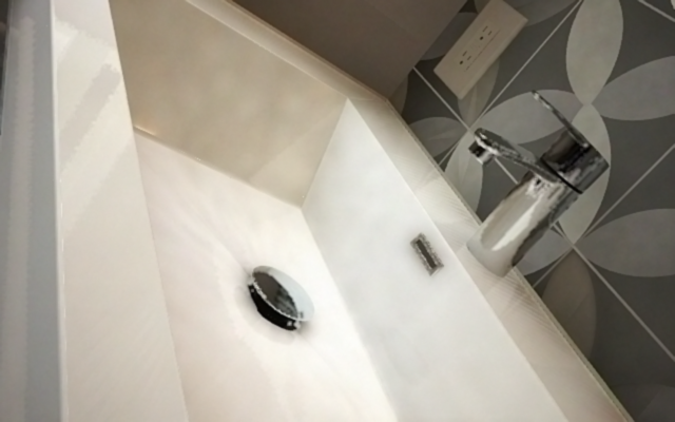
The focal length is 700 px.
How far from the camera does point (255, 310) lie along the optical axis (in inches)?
23.60

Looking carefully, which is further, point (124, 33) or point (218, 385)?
point (124, 33)

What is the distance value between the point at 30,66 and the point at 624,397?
0.535 metres

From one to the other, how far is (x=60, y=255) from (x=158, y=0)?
483mm

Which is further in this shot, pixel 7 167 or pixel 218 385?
pixel 218 385

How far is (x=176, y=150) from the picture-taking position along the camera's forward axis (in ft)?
2.374

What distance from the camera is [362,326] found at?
67.5cm

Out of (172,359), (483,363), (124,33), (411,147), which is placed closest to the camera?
(172,359)

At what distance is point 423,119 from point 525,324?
1.275 ft

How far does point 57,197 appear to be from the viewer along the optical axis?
31.2cm

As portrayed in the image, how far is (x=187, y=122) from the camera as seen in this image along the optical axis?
730mm

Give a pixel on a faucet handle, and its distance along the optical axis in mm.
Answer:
[577,165], 620 mm

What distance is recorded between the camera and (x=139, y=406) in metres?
0.247

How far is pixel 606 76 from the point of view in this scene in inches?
28.67

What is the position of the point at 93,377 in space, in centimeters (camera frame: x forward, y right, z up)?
(24.4, -8.6, -5.8)

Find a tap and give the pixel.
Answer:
(544, 194)

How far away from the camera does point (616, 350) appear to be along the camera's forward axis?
0.618 m

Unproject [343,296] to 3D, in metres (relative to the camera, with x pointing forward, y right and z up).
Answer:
(0.711, 0.006, -0.088)

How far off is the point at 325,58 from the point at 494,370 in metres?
0.518
